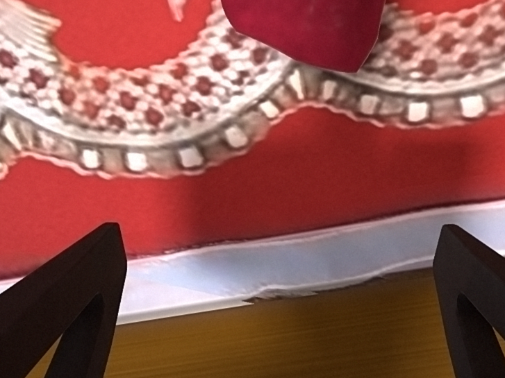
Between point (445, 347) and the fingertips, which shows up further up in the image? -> the fingertips
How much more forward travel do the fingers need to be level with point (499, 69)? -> 3.2 inches
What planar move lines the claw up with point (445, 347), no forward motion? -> right 3.1 inches, then down 5.4 inches
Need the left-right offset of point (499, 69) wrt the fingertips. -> right 3.2 inches
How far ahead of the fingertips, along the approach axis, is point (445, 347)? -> 2.6 inches
